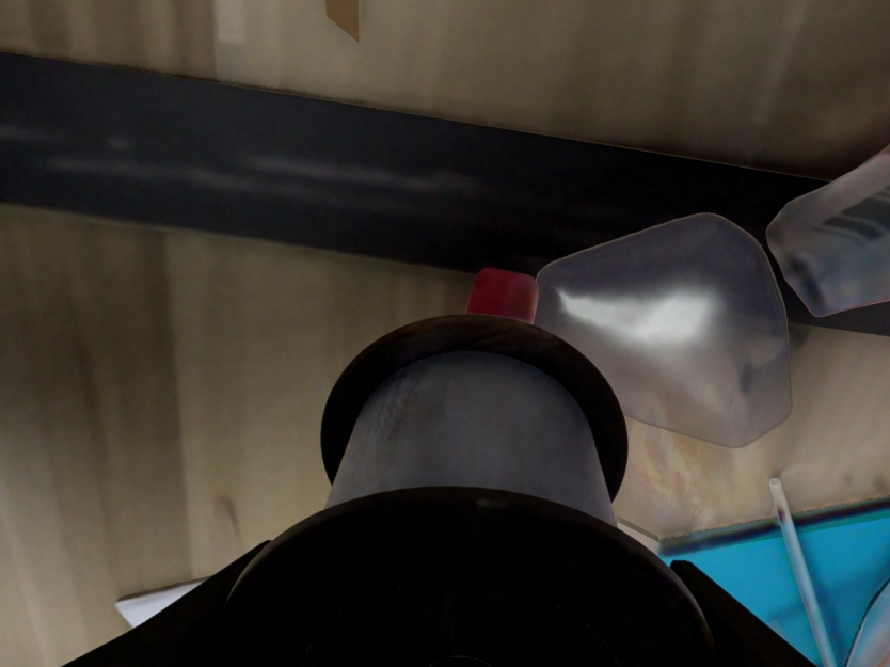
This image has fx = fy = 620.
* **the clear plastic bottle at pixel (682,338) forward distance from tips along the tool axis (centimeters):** 7.7
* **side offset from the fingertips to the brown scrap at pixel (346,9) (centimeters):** left 4.3
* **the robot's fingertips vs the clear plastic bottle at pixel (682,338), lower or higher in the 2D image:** lower
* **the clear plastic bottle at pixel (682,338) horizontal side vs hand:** right
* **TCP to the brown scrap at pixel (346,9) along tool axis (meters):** 0.124
